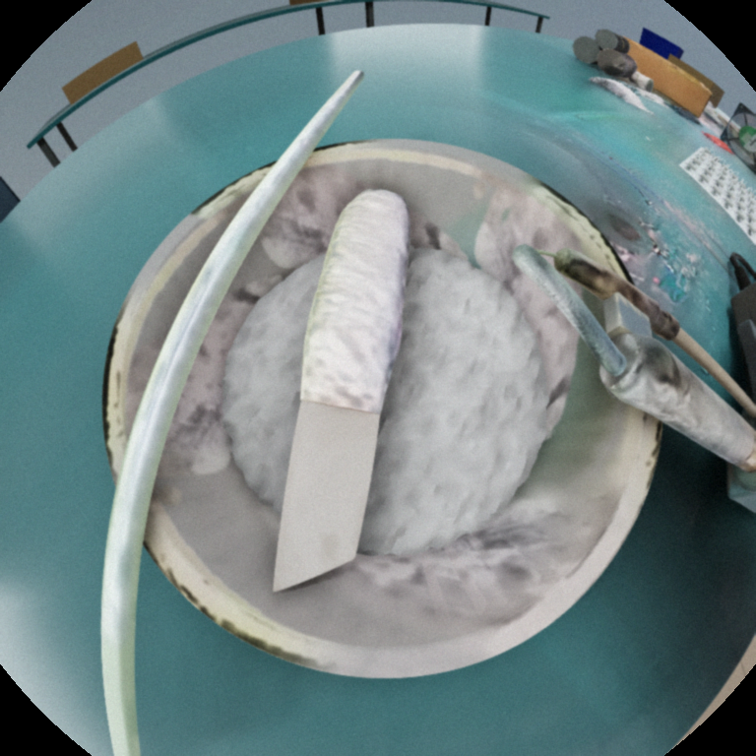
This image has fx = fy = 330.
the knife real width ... 0.018 m
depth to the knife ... 0.068 m
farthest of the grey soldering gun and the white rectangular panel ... the white rectangular panel
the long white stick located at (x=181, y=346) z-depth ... 0.053 m
